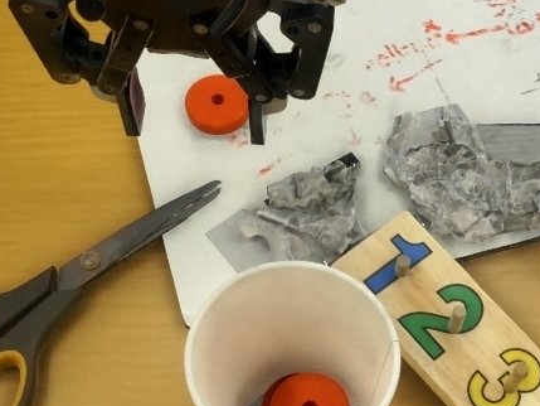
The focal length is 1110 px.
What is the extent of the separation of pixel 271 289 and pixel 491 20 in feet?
0.900

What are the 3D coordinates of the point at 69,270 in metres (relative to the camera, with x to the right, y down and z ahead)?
(-0.104, 0.036, 0.597)

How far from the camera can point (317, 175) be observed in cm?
60.0

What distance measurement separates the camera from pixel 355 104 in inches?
25.54

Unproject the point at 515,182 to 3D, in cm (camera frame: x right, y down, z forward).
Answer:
(13.5, -1.2, 60.2)

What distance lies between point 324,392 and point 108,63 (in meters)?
0.181

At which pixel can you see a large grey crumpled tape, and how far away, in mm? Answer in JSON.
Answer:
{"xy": [477, 214], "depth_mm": 589}

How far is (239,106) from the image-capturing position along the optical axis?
640 millimetres

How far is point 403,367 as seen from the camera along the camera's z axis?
56.8cm

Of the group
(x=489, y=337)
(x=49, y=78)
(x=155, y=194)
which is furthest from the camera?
(x=49, y=78)

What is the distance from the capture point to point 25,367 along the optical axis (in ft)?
1.857

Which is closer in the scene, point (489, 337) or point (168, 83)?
point (489, 337)

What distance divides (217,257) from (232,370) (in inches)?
3.82

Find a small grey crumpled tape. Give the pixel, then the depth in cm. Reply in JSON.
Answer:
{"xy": [321, 228], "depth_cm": 58.9}

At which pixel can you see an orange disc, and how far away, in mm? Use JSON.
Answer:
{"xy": [331, 394], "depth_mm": 522}

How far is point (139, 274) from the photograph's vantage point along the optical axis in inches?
23.85

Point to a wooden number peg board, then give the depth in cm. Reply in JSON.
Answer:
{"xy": [481, 367], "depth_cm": 54.1}

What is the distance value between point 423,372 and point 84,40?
0.228 m

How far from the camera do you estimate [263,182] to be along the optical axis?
0.624 metres

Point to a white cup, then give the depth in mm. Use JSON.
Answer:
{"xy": [232, 371], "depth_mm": 517}

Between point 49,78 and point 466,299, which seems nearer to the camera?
point 466,299

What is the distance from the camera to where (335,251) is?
0.583m
